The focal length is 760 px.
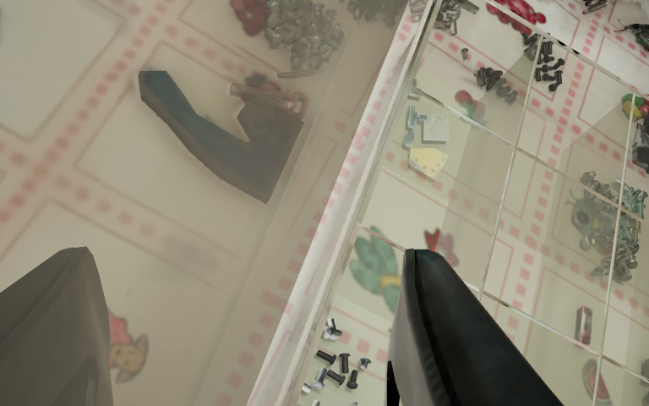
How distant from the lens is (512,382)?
0.057 meters

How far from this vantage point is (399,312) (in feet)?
0.249

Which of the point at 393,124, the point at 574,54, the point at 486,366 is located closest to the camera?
the point at 486,366

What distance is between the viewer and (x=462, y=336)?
0.065 meters

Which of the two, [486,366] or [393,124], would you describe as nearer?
[486,366]

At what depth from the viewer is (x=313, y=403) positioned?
230 millimetres

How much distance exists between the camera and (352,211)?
0.215 metres

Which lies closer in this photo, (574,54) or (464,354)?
(464,354)

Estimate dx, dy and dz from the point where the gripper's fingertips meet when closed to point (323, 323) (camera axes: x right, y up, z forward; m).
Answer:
(0.009, -0.020, 0.110)

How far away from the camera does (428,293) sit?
2.88 inches

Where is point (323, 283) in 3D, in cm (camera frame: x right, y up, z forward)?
(0.0, -2.1, 19.9)

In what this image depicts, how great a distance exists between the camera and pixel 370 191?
0.722 feet

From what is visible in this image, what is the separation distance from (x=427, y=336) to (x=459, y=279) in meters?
0.014

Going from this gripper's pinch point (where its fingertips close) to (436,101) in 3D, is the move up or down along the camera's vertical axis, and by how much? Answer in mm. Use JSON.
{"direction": "up", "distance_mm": 44}

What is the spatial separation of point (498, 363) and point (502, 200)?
0.604 feet

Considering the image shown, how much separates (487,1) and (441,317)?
0.232m

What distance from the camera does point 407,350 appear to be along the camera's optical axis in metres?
0.068

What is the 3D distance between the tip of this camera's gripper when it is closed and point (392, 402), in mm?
21

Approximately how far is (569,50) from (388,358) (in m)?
0.234

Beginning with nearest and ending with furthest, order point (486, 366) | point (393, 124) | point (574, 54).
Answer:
1. point (486, 366)
2. point (393, 124)
3. point (574, 54)

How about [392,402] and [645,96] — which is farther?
[645,96]

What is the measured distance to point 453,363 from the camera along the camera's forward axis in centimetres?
6.0

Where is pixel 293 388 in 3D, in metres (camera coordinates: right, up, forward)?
(-0.008, -0.046, 0.186)

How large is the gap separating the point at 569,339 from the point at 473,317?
17.1 centimetres

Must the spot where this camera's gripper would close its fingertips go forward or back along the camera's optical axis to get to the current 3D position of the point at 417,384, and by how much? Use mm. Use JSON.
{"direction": "back", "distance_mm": 24}

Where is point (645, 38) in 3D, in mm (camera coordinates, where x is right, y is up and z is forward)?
(161, 83, 381)
